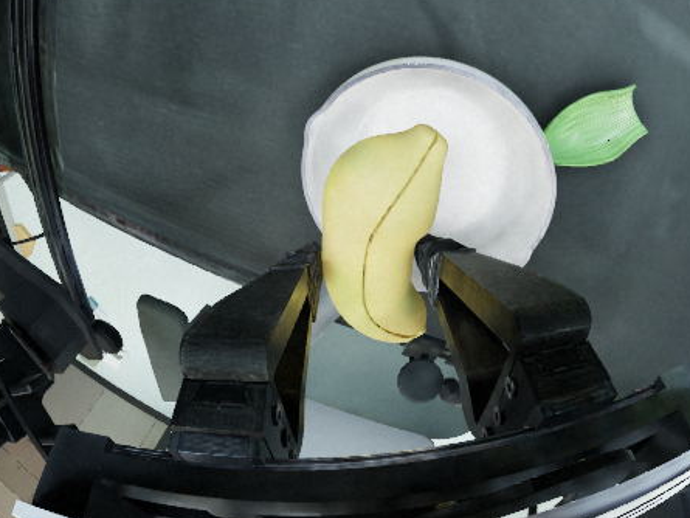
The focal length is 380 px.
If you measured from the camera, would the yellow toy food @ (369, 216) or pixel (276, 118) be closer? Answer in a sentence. The yellow toy food @ (369, 216) and pixel (276, 118) differ in depth, and the closer of them is the yellow toy food @ (369, 216).
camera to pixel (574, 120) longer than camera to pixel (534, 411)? Yep.
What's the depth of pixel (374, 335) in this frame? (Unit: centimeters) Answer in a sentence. In this image, the depth of pixel (374, 335) is roughly 14.8 centimeters.
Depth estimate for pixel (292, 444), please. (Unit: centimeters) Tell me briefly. The z-distance from the camera to pixel (292, 444) is 9.6 centimeters.
